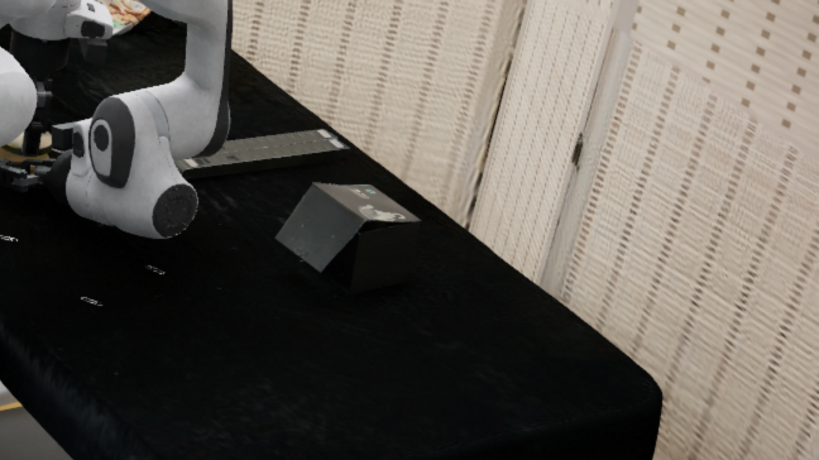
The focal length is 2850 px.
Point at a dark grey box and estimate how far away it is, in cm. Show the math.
Location: (354, 217)
Endpoints: (301, 198), (409, 273)
Size in pixels = sqrt((409 - 301)**2 + (273 - 198)**2) = 131 px
Real size ~ 17.3 cm
Depth = focal length * real size / size in pixels = 2850 * 17.3 / 131 = 376.4 cm
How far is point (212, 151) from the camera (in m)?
3.552
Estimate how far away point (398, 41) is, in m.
4.319
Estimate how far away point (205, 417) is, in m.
3.286
